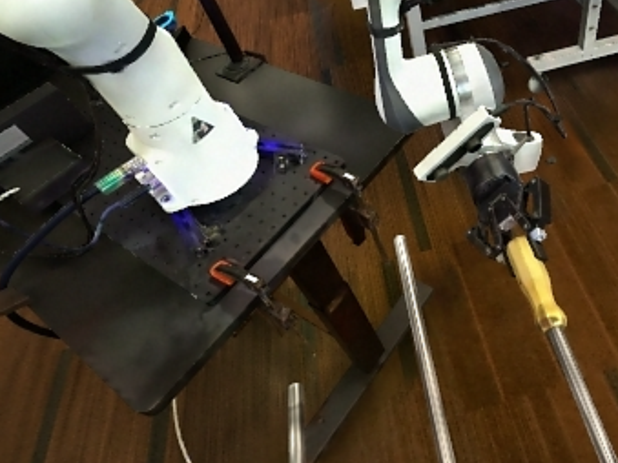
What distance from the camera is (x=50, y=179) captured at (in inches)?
36.78

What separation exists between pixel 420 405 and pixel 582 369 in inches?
18.20

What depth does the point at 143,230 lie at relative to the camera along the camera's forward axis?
84.3 cm

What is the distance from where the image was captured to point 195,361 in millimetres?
678

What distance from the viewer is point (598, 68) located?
177.8 centimetres

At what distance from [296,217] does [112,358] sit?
0.301 m

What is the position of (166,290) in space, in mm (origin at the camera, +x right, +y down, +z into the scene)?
(-188, 84, 768)

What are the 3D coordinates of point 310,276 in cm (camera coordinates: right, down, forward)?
(1.6, 8.3, 91.0)

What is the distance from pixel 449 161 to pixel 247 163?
32.5 cm

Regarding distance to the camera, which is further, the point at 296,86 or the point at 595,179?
the point at 595,179

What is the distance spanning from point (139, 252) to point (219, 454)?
828 mm

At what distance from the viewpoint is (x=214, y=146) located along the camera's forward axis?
2.386 ft

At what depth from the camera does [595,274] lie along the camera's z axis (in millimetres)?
1282

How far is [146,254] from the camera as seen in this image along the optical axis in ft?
2.651

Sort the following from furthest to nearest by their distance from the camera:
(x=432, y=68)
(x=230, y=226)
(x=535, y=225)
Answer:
(x=230, y=226)
(x=432, y=68)
(x=535, y=225)

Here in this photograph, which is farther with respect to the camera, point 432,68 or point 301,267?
point 301,267

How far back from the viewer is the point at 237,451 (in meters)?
1.399

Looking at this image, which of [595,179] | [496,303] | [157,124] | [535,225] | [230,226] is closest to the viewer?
[535,225]

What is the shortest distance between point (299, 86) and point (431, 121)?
0.405m

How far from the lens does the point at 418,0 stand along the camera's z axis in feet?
1.734

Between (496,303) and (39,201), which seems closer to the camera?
(39,201)

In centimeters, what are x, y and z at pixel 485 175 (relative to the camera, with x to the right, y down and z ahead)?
(24.1, -7.5, 59.3)

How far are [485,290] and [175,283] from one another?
3.189 ft
